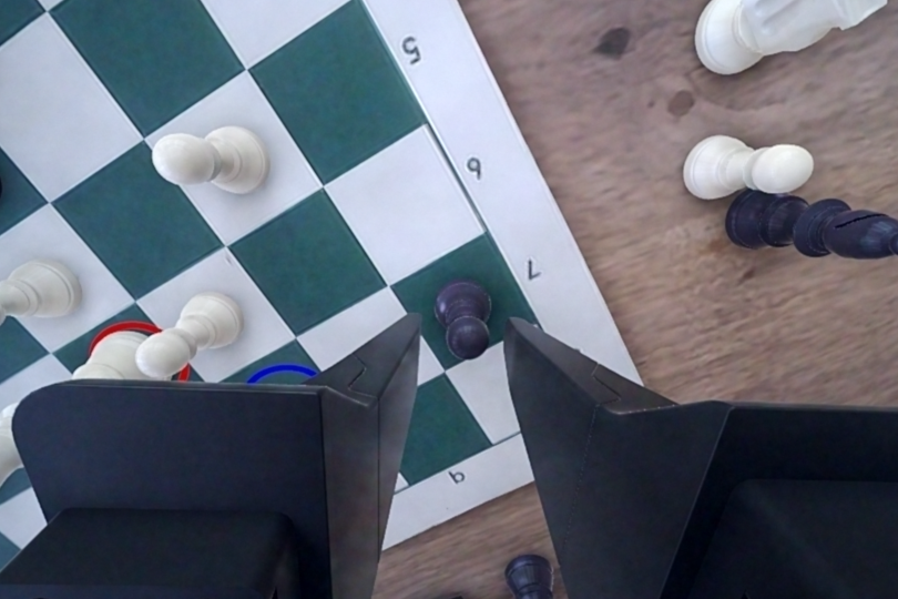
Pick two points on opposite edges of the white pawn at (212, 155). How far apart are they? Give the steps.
Actual size ≈ 3.2 cm
Endpoints: (154, 147), (270, 164)
Size in the image = √((270 - 154)² + (164 - 147)²) = 117 px
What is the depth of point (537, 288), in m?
0.13
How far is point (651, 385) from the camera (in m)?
0.15
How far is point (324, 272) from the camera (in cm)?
12.8
